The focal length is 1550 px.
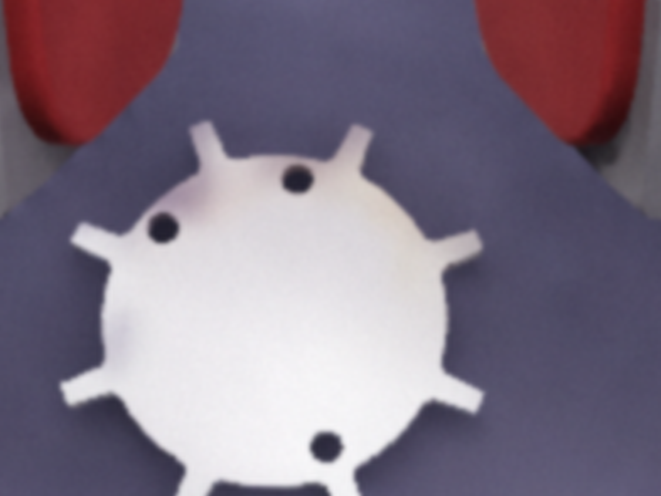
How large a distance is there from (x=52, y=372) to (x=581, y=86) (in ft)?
0.228

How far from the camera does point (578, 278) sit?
160 millimetres

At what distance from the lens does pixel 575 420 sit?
0.155 meters

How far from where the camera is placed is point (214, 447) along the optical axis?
152 millimetres

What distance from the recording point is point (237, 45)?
16.9 cm

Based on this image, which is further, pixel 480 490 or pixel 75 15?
pixel 480 490

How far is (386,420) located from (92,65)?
53 millimetres

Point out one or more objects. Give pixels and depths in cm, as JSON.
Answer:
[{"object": "toothed plate", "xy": [345, 359], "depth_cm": 15.5}]

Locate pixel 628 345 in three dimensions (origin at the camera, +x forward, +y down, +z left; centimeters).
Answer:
(15.8, 1.0, -3.0)

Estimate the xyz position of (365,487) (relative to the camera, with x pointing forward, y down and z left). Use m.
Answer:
(0.153, 0.024, -0.004)

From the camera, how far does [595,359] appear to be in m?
0.157

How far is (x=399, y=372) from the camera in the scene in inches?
6.07

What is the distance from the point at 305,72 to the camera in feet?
0.550

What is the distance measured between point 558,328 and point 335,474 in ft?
0.091

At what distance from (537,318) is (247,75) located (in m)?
0.040

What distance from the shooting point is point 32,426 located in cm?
15.6
